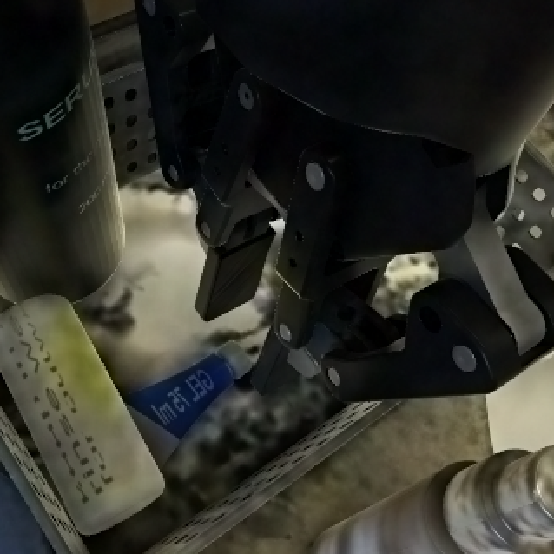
- Estimate the camera's range to the white bottle located at (103, 474). Measure in cm.
- About 21.4 centimetres
- Tell me if the black bottle located at (25, 179) is farther away than point (330, 481).
- No
- Measure how far the black bottle located at (25, 179) and the white bottle located at (103, 474) are from each other. Measure in cm.
- About 9.1 centimetres
- point (290, 273) further from lens than point (329, 188)
- Yes
- Work out how far point (122, 105) is from the camera's viewpoint. Measure in cm.
- About 26.8 centimetres
- what is distance of point (481, 160) to the camera
Measure in cm.
- About 12.9 centimetres
- Find the distance between point (455, 429) and the camera. Measure in cm.
- About 29.0 centimetres
- Estimate how far from the lens point (313, 115) is. Measure in cm.
- About 15.2 centimetres
